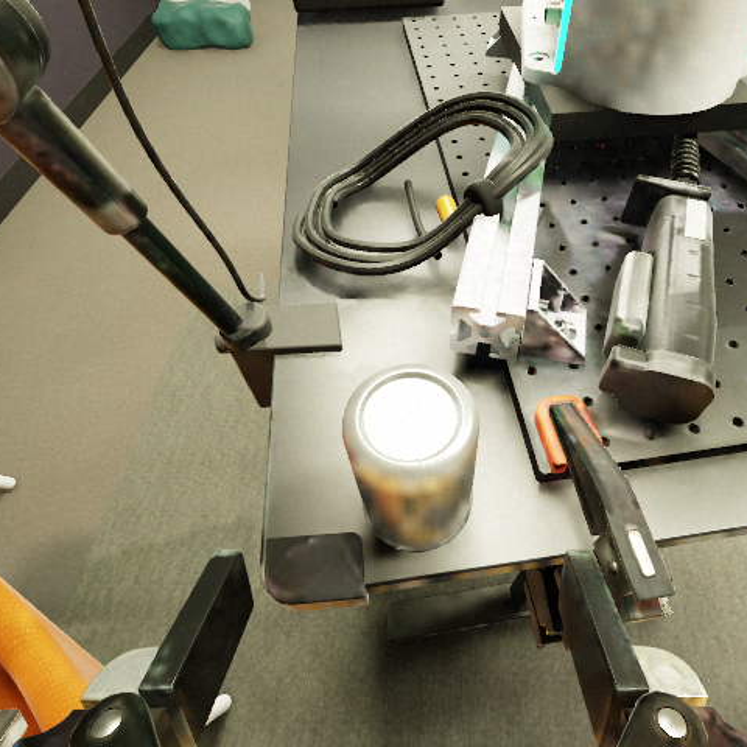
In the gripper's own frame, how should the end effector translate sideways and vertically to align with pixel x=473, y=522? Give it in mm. right 27 and down 64
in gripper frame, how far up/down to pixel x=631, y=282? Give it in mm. up 40
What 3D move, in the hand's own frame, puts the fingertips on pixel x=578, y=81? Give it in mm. right 112, up 153 and forward 298
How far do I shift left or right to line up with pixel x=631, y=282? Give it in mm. right 116
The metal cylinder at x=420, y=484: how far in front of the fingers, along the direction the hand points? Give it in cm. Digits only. 2.8
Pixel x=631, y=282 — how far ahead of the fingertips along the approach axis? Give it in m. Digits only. 0.153
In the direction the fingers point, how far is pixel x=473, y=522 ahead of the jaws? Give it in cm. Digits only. 7.8
